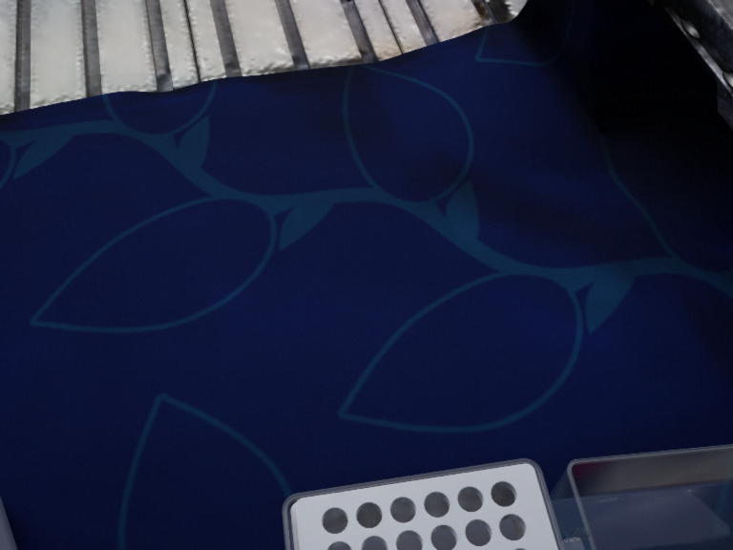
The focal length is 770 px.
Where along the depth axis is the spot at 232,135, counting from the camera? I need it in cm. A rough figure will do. 42cm
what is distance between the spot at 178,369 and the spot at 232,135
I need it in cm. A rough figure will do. 14cm
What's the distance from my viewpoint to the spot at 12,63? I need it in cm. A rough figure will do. 46cm
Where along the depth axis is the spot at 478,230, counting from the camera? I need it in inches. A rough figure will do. 15in
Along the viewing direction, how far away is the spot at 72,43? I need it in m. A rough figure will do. 0.47m
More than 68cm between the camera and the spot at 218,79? No
